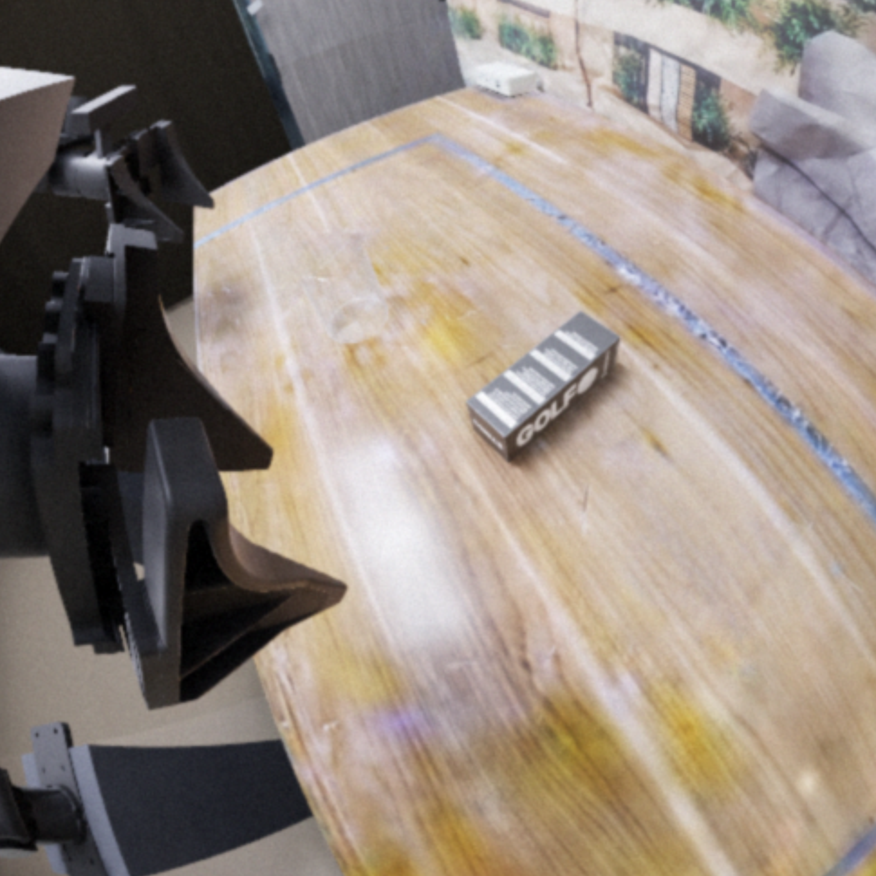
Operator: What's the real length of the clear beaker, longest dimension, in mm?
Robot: About 116mm.
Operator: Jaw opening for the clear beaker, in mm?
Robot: About 67mm.
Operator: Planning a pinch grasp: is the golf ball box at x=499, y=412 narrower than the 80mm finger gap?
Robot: Yes.
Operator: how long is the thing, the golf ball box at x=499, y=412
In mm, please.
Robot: About 134mm.
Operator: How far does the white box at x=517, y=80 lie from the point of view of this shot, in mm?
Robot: About 777mm.
